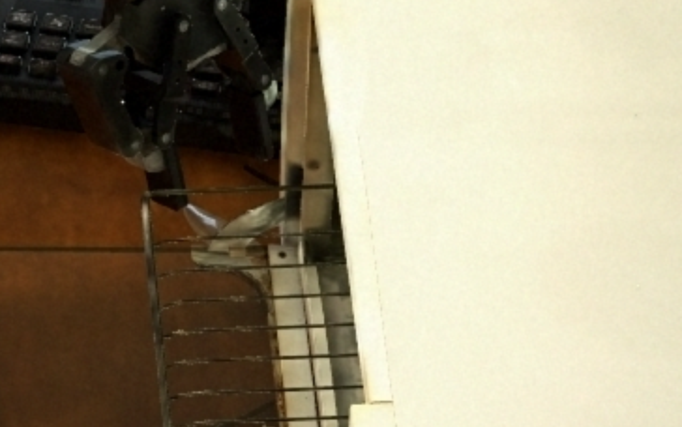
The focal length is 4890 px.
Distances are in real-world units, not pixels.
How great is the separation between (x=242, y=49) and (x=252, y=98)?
3.4cm

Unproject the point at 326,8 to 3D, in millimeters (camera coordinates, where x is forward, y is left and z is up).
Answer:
(2255, 6, 95)

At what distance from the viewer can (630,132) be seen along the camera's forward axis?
7.225 ft

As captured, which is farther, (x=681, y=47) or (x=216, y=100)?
(x=216, y=100)

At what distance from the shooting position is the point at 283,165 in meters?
2.37

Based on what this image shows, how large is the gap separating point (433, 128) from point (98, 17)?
375mm

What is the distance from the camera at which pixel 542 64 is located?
2.23 metres

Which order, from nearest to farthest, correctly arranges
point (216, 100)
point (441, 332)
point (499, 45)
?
point (441, 332) < point (499, 45) < point (216, 100)

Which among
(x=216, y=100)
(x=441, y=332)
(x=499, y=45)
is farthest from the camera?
(x=216, y=100)

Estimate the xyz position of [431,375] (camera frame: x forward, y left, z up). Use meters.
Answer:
(2.086, -0.039, -0.069)

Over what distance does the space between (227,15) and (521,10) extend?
0.563 feet

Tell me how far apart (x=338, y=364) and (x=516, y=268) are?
0.22m

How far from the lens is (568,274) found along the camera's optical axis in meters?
2.13

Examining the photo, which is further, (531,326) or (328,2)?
(328,2)

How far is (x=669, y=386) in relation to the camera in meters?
2.09

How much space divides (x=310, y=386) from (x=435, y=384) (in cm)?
24.6

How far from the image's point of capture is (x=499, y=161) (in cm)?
218.4

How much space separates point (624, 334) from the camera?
2.11 m

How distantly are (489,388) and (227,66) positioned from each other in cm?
37.0

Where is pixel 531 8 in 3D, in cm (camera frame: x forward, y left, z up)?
(226.2, -8.8, 9.5)

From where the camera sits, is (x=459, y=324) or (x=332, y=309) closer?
(x=459, y=324)

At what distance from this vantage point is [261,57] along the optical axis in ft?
7.85

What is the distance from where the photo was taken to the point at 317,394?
232.4 cm
